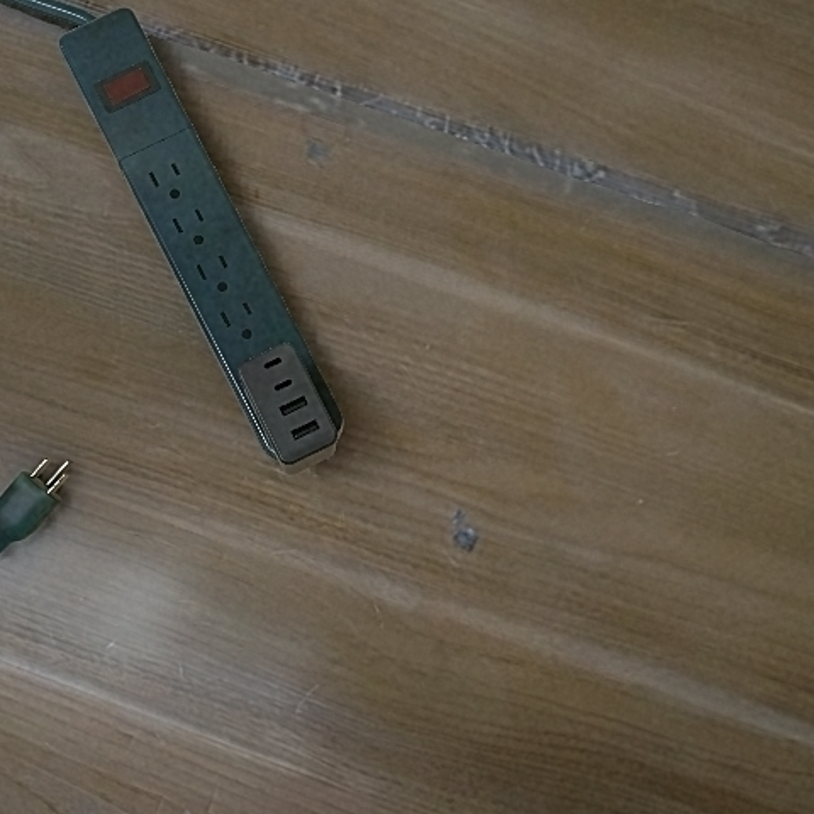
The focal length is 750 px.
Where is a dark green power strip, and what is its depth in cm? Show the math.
Location: (139, 107)
Edges: (162, 255), (238, 216)
Span in the image = √((238 - 162)² + (255 - 216)²) = 85 px
Physical span ≈ 4.5 cm
Depth = focal length × physical span / span in the image = 750 × 4.5 / 85 = 39.7 cm
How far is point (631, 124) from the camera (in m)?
0.440
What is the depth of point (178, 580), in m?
0.411
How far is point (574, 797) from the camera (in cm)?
40.3
